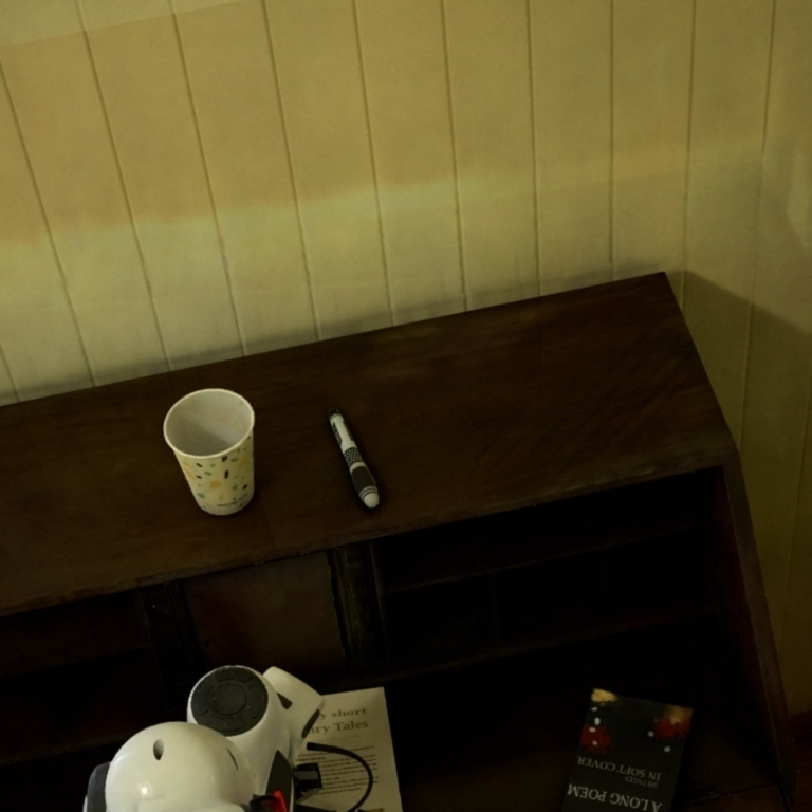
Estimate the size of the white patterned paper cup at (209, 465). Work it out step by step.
Real size ≈ 12.8 cm
Edges: (209, 389), (209, 512)
Size in the image = 512 - 389 = 123 px
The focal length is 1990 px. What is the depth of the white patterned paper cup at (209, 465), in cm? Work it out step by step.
Depth = focal length × real size / size in the image = 1990 × 12.8 / 123 = 207.1 cm
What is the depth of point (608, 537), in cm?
211.2
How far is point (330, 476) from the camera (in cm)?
204.1
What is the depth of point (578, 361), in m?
2.118
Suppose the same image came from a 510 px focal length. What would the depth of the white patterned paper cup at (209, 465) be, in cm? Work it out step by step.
Depth = focal length × real size / size in the image = 510 × 12.8 / 123 = 53.1 cm
